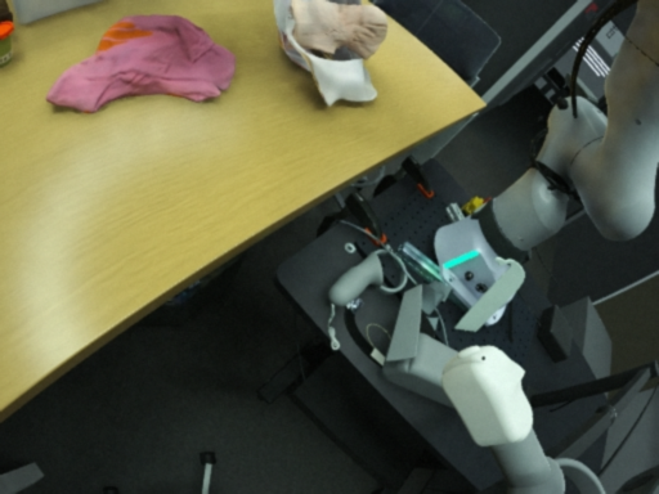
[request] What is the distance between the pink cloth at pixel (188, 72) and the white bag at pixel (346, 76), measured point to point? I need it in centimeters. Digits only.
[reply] 24.4
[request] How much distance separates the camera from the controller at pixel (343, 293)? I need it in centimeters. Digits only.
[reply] 44.8
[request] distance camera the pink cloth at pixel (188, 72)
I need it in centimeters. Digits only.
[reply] 34.7
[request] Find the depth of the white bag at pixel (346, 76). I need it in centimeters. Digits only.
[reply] 46.1
